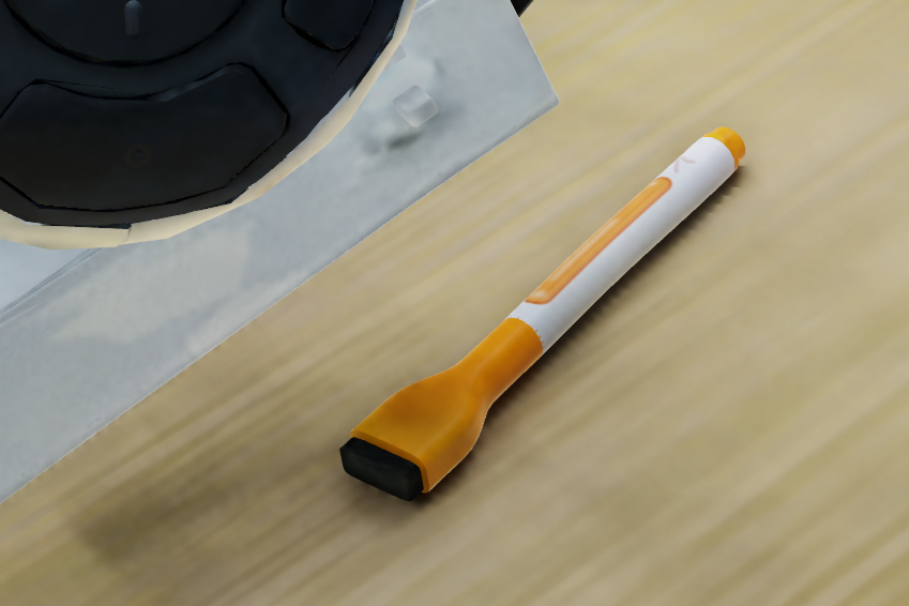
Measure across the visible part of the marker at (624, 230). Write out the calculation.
Physical size ≈ 1.0 cm
Opposite edges: (612, 217), (646, 253)
Apparent size = √((646 − 612)² + (253 − 217)²) = 50 px
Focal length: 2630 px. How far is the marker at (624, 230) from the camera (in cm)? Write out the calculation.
Depth = focal length × physical size / apparent size = 2630 × 1.0 / 50 = 52.6 cm
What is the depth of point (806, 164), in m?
0.57
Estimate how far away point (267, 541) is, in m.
0.50
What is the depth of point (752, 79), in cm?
59.4
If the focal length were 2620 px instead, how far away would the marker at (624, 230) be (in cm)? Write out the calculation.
Depth = focal length × physical size / apparent size = 2620 × 1.0 / 50 = 52.4 cm
